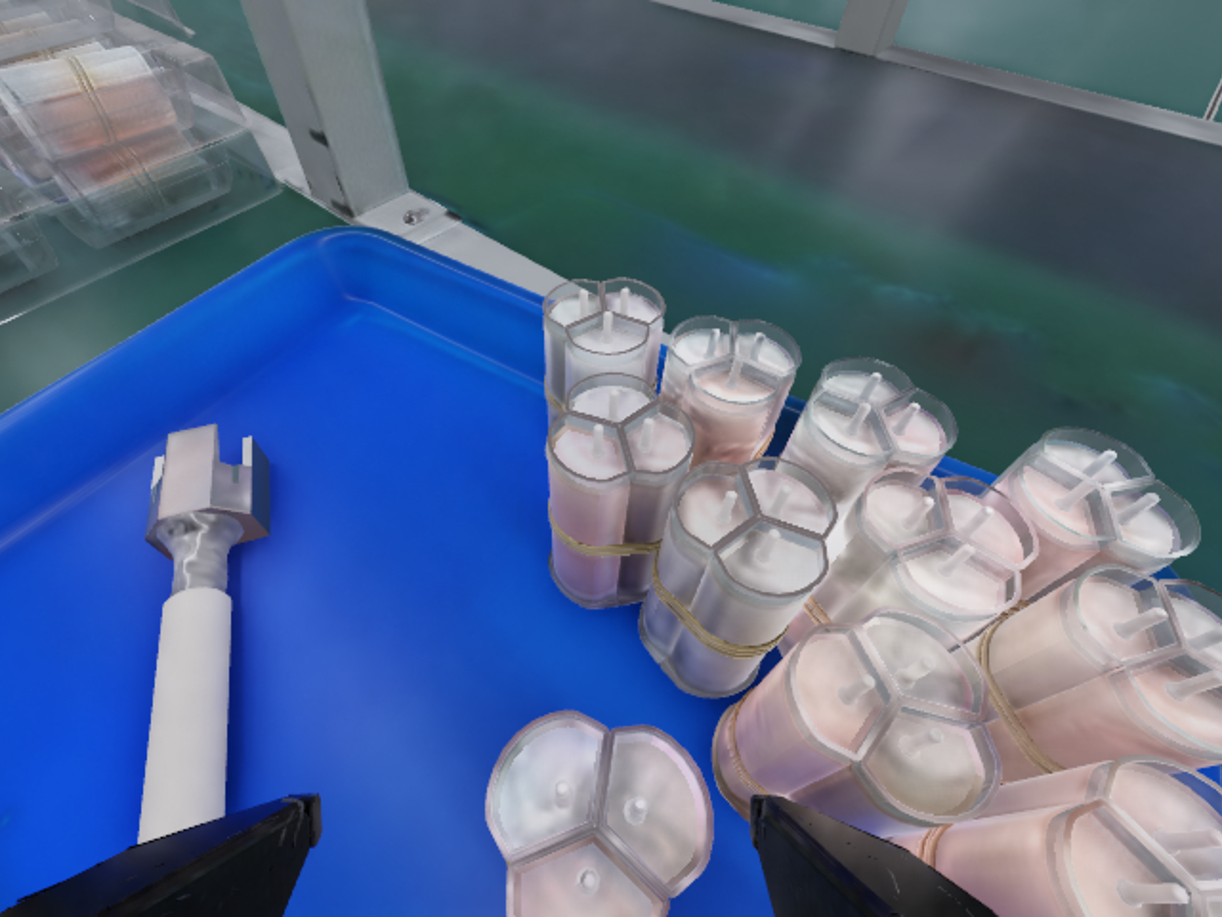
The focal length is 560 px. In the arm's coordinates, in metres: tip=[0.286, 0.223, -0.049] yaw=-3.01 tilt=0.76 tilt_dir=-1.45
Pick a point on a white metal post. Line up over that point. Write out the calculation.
White metal post: pixel (300, 58)
Where the gripper would land: (544, 830)
Offset right in the picture ≈ -0.120 m
Offset up in the picture ≈ 0.282 m
Picture right, in the arm's axes = (cos(yaw), sin(yaw)) = (cos(-3.01), sin(-3.01)) = (-0.991, -0.131)
Picture up, in the arm's axes = (-sin(yaw), cos(yaw)) = (0.131, -0.991)
Move = offset right · picture right + offset up · picture up = -0.120 · (-0.991, -0.131) + 0.282 · (0.131, -0.991) = (0.156, -0.264) m
Goal = tip + move = (0.286, 0.223) + (0.156, -0.264) = (0.442, -0.041) m
Length of the move = √(0.156² + (-0.264)²) = 0.307 m
Lined up before the move (within 0.02 m)? 0.307 ≥ 0.02, so no
